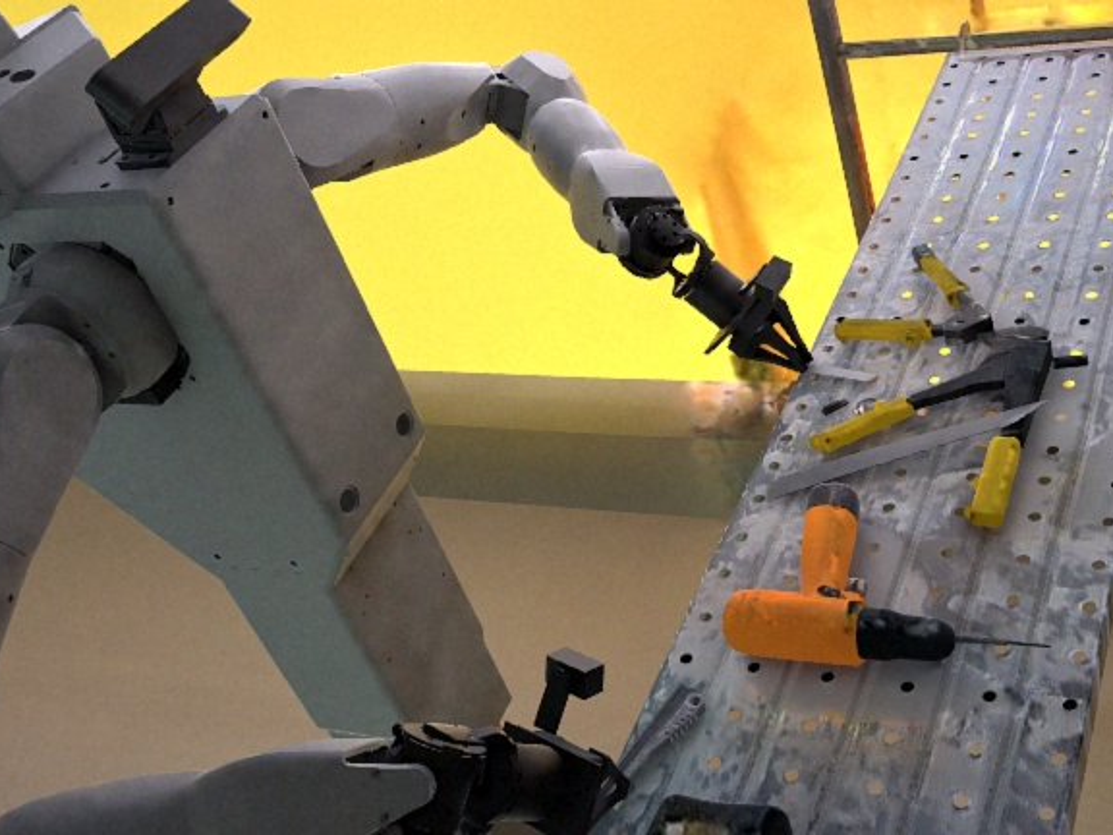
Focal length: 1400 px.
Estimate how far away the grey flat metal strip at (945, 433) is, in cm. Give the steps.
Actual size ≈ 28.0 cm
Edge pixels: (776, 487), (1045, 403)
Size in the image = √((1045 − 776)² + (487 − 403)²) = 282 px
Depth = focal length × actual size / size in the image = 1400 × 28.0 / 282 = 139.0 cm
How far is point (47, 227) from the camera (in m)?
1.256
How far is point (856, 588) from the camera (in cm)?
125.4
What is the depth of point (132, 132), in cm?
122.1
